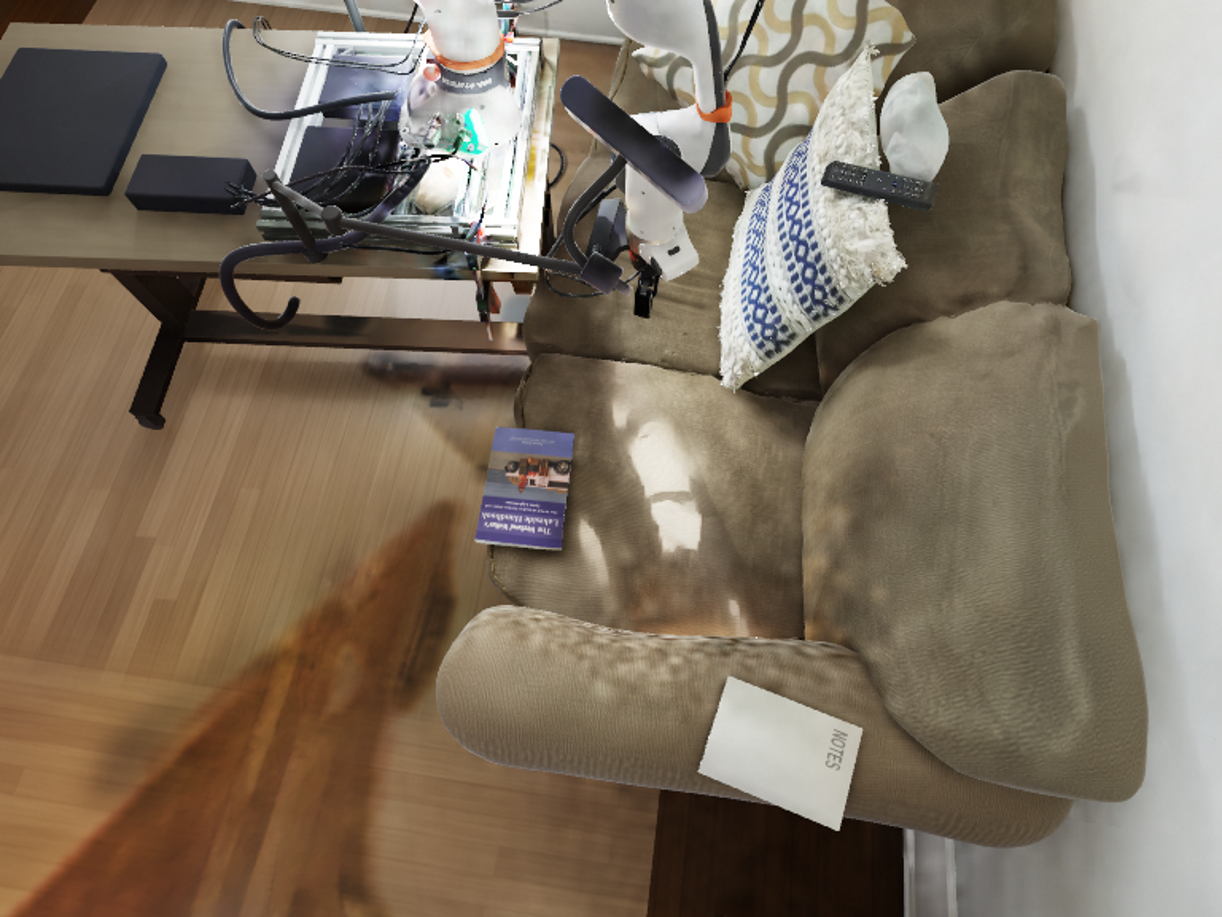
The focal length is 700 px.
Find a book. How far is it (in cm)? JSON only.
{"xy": [529, 472], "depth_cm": 132.5}
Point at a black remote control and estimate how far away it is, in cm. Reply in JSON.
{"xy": [917, 196], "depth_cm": 112.7}
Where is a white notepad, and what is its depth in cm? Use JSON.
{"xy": [793, 764], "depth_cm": 91.0}
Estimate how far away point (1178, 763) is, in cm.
84.8
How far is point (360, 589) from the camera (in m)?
1.745
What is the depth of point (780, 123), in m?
1.453
